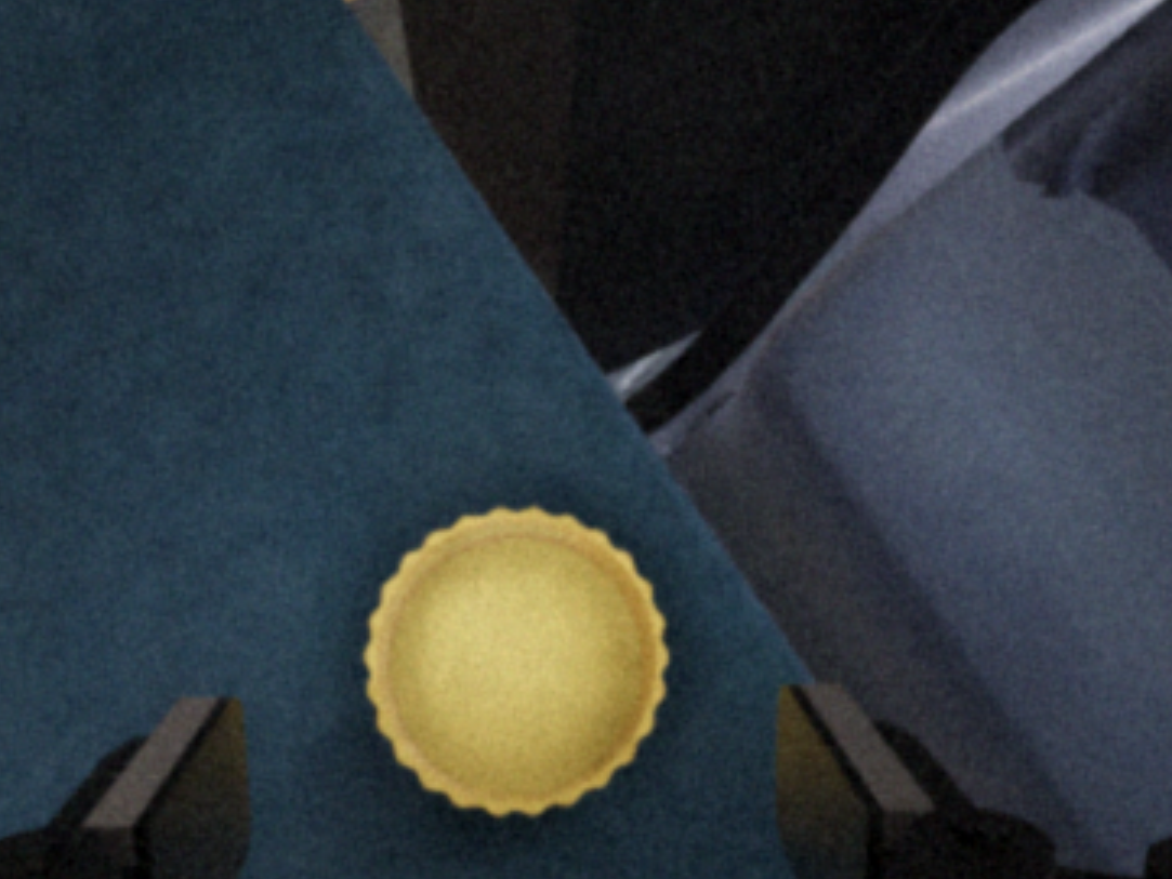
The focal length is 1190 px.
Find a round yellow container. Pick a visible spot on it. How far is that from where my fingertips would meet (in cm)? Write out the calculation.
Where the fingertips would meet: pixel (511, 761), depth ≈ 15.1 cm
Round yellow container: pixel (491, 627), depth ≈ 19.6 cm
Ahead = object depth - fingertip depth = 19.6 - 15.1 = 4.5 cm
Right of the fingertips ≈ -0.3 cm
Down from the fingertips ≈ -1.2 cm
Straight-line distance = √(ahead² + right² + down²) = √(4.5² + (-0.3)² + (-1.2)²) = 4.7 cm
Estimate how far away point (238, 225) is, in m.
0.215
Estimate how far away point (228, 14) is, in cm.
22.5
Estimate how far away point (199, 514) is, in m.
0.203
